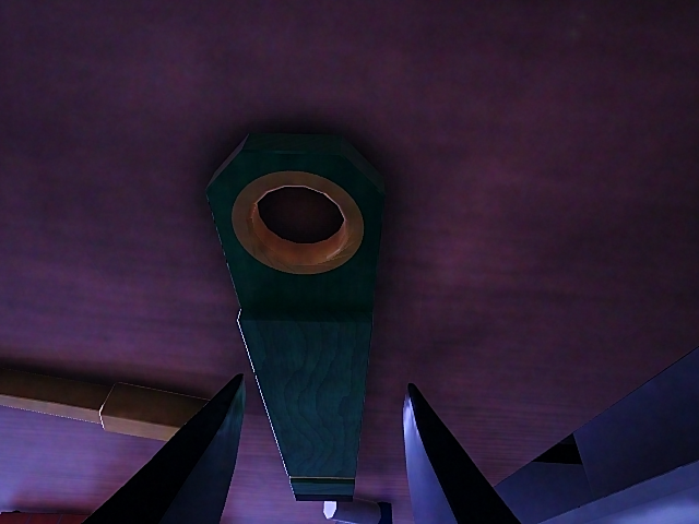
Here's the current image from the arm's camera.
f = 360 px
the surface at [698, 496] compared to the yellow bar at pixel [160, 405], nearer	the yellow bar at pixel [160, 405]
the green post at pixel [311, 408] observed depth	4 in
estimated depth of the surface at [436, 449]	3 in
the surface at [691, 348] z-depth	4 in
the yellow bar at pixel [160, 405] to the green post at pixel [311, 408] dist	2 in
